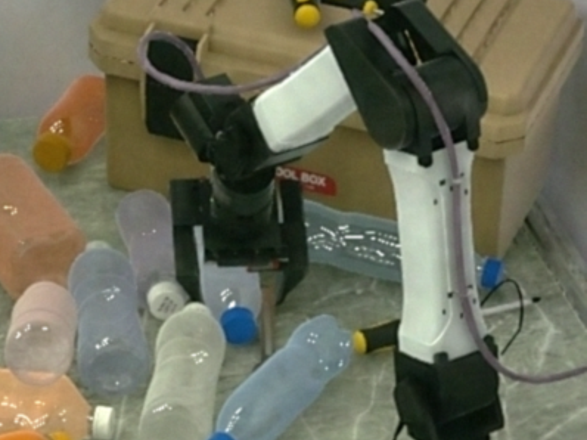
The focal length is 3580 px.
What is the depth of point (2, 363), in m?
3.39
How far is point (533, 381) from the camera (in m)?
3.16
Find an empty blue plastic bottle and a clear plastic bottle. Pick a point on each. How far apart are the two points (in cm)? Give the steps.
Empty blue plastic bottle: at (260, 394), depth ≈ 326.1 cm
Clear plastic bottle: at (177, 387), depth ≈ 325.4 cm
Offset across the image ≈ 7.6 cm
Depth offset = 326.1 − 325.4 = 0.7 cm
Straight-line distance = √(offset across the image² + depth offset²) = √(7.6² + 0.7²) = 7.6 cm
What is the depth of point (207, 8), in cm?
352.8
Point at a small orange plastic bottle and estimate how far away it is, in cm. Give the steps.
Location: (77, 118)
Edges: (59, 99), (102, 135)
Span in pixels = √((102 − 59)² + (135 − 99)²) = 56 px
Physical span ≈ 5.9 cm
Distance = focal length × physical span ÷ span in pixels = 3580 × 5.9 ÷ 56 = 377.2 cm
